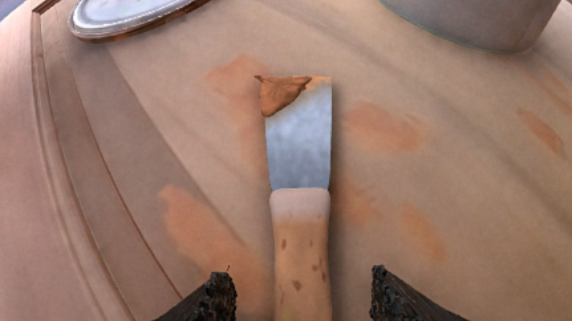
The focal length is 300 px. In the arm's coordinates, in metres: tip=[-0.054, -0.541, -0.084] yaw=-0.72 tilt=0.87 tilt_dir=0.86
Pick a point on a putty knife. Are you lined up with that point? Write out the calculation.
Putty knife: pixel (295, 124)
Going straight down, the gripper lands at: (301, 287)
Gap right in the picture ≈ -0.001 m
Gap up in the picture ≈ 0.076 m
Picture right, in the arm's axes = (cos(yaw), sin(yaw)) = (cos(-0.72), sin(-0.72)) = (0.752, -0.659)
Picture up, in the arm's axes = (-sin(yaw), cos(yaw)) = (0.659, 0.752)
Move = gap right × picture right + gap up × picture up = -0.001 × (0.752, -0.659) + 0.076 × (0.659, 0.752) = (0.049, 0.058) m
Goal = tip + move = (-0.054, -0.541) + (0.049, 0.058) = (-0.005, -0.483) m
Distance to move = √(0.049² + 0.058²) = 0.076 m
Lined up (within 0.02 m)? 0.076 ≥ 0.02, so no
